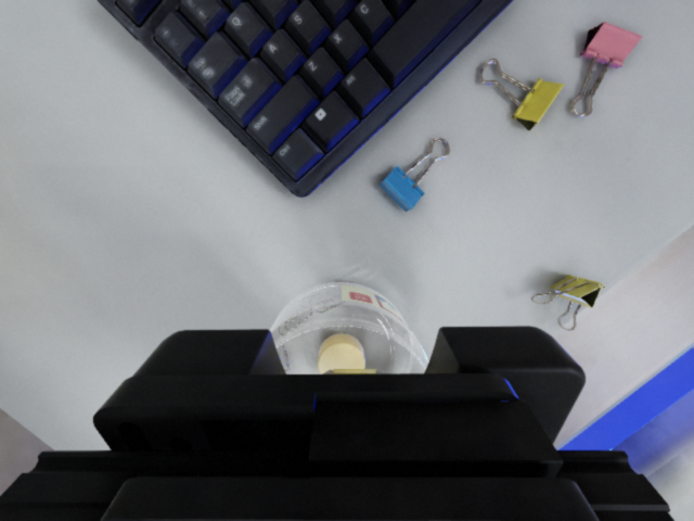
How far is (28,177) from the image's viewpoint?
17.4 cm

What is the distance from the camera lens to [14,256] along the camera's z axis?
0.596ft

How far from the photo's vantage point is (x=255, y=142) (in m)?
0.155

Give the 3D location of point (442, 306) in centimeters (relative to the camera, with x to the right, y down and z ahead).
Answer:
(6.9, 3.3, 19.6)

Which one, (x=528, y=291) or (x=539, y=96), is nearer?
(x=539, y=96)

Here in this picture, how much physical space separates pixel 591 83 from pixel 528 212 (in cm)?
8.7

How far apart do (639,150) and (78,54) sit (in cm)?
35.9

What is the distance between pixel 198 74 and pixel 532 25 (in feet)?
0.651

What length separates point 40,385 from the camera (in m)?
0.196

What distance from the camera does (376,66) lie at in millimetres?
152

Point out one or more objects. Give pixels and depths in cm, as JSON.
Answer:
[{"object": "pink clip", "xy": [598, 47], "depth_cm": 16.7}, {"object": "yellow clip", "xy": [575, 286], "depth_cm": 18.2}, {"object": "blue clip", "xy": [405, 194], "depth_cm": 17.3}]

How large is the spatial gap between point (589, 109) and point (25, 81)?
349 millimetres

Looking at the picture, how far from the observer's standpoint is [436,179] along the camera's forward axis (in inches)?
7.16

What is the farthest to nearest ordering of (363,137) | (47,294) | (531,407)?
(47,294) → (363,137) → (531,407)

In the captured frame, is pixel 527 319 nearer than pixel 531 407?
No

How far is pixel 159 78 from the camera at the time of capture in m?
0.167

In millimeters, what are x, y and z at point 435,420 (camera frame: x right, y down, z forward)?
(11, 21, 36)

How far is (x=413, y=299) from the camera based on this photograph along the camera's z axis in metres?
0.194
